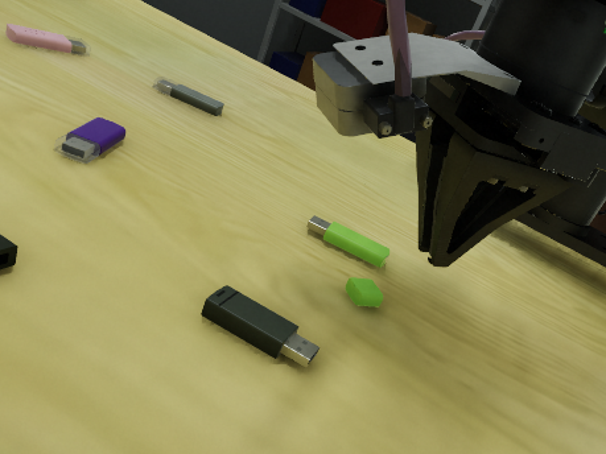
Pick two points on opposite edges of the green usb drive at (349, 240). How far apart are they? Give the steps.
Real size: about 5.2 cm
Edges: (309, 220), (385, 258)
Size in the image = sqrt((385 - 309)^2 + (258 - 220)^2) = 85 px
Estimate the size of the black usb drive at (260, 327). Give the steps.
Real size: about 5.0 cm
Edges: (208, 297), (312, 357)
Size in the image = sqrt((312 - 208)^2 + (357 - 297)^2) = 120 px
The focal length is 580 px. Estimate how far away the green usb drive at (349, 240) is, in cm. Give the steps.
Distance = focal length * real size / size in the image = 580 * 5.2 / 85 = 35.5 cm
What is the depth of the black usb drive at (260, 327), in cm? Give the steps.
Distance = focal length * real size / size in the image = 580 * 5.0 / 120 = 24.2 cm
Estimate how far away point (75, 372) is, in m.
0.19
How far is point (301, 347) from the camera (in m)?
0.24
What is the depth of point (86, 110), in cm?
37.0
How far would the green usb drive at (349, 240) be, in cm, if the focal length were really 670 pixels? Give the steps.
Distance = focal length * real size / size in the image = 670 * 5.2 / 85 = 41.0 cm
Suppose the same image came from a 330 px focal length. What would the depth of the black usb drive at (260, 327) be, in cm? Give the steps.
Distance = focal length * real size / size in the image = 330 * 5.0 / 120 = 13.8 cm
